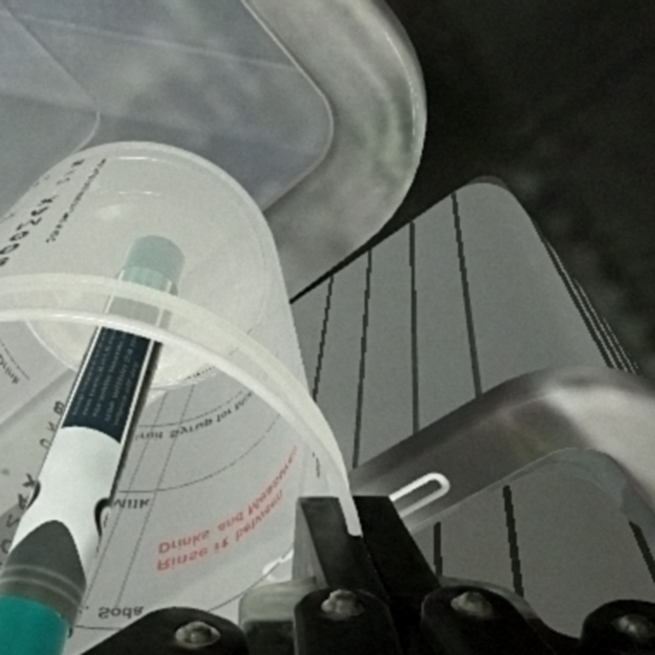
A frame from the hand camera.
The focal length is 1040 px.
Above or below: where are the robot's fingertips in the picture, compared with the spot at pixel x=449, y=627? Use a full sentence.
The robot's fingertips appear above the spot at pixel x=449, y=627 in the picture.
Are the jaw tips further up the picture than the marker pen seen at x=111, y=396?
No.
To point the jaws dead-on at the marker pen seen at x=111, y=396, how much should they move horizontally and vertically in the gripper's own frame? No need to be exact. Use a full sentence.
Lining the jaws up with the marker pen seen at x=111, y=396 requires a translation of 4 centimeters to the left and 1 centimeter up.
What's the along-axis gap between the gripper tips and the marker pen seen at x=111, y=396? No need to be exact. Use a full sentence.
To be level with the marker pen seen at x=111, y=396, the gripper must still advance 5 centimeters.
